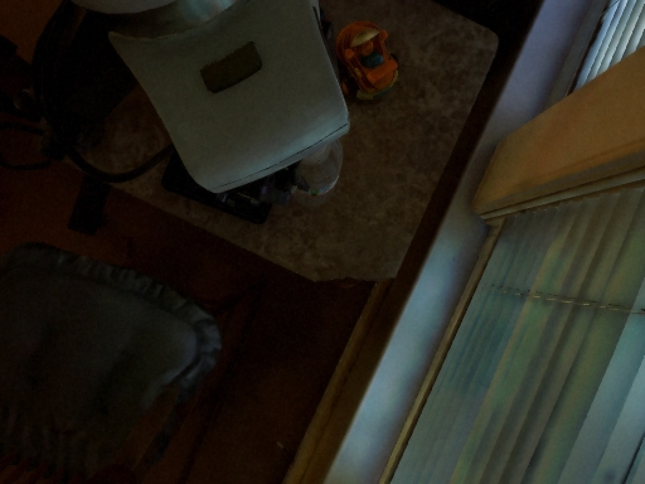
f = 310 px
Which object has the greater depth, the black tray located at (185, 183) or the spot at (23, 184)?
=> the spot at (23, 184)
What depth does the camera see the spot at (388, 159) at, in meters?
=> 0.528m
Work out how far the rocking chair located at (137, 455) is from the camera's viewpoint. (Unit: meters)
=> 0.425m
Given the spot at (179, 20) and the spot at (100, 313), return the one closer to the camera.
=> the spot at (179, 20)
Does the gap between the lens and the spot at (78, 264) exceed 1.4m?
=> no
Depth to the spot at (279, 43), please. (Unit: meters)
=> 0.104m
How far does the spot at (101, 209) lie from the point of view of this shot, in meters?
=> 0.964m
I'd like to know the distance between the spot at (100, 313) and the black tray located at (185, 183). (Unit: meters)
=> 0.336m
